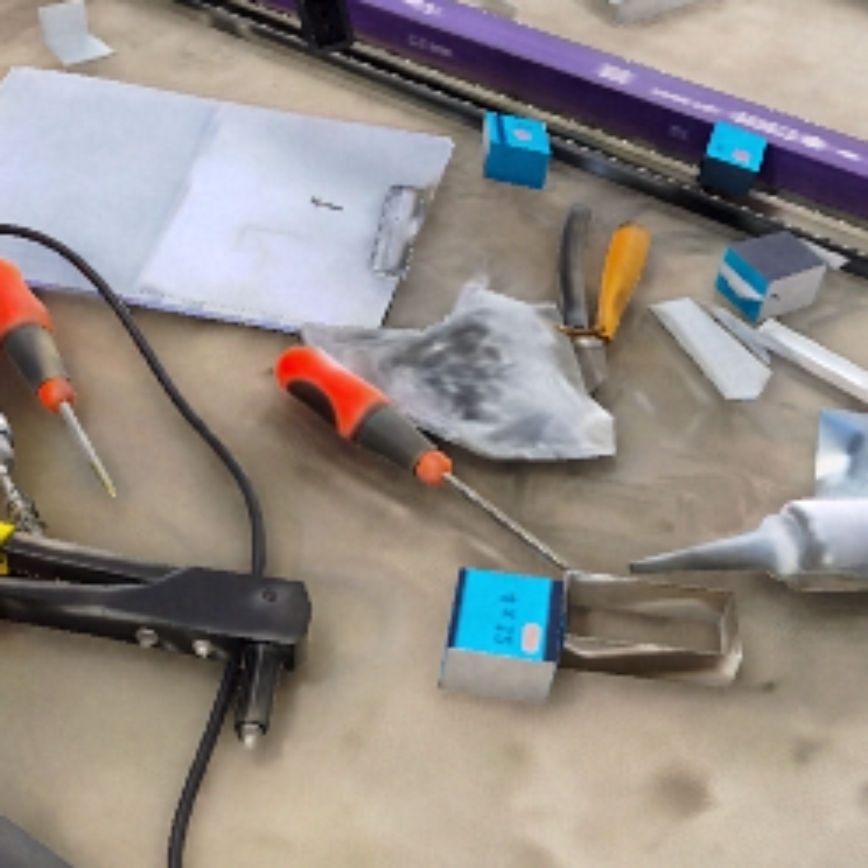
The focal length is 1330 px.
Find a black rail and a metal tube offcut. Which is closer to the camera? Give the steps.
Black rail: at (677, 183), depth ~ 93.4 cm
Metal tube offcut: at (614, 659), depth ~ 63.2 cm
Comparison: 63.2 < 93.4
Closer to the camera: metal tube offcut
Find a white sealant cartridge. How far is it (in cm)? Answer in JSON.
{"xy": [855, 547], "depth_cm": 66.7}
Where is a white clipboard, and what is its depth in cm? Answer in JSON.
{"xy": [218, 243], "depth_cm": 82.0}
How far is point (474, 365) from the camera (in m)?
0.75
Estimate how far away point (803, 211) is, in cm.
92.4
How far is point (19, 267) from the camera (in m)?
0.79
